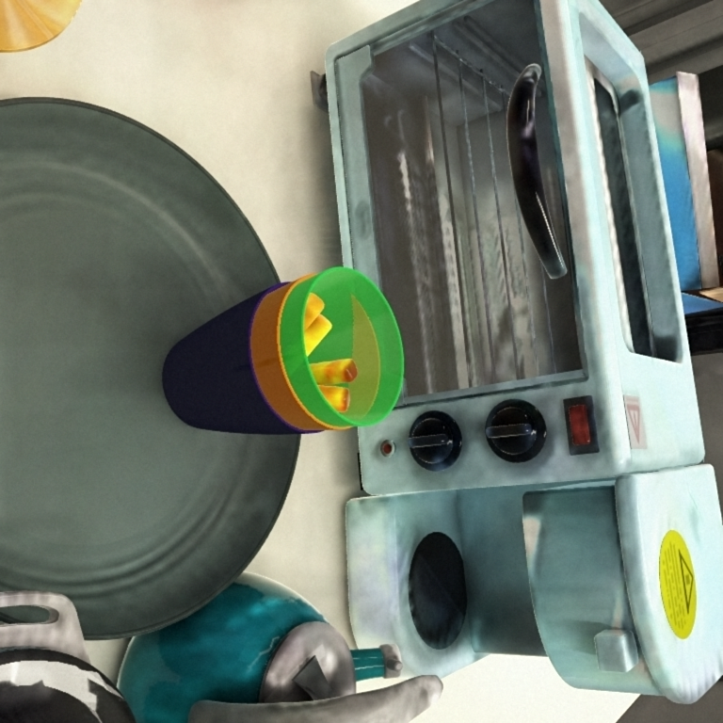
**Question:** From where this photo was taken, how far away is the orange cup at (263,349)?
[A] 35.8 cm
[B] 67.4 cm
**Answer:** A

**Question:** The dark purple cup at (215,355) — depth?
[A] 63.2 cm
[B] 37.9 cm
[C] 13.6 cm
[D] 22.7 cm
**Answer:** B

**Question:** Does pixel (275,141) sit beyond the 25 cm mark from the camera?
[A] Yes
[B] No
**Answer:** A

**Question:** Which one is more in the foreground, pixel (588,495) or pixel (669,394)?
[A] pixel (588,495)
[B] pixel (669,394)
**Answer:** A

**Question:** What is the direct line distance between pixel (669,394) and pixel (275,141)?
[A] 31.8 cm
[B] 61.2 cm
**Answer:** A

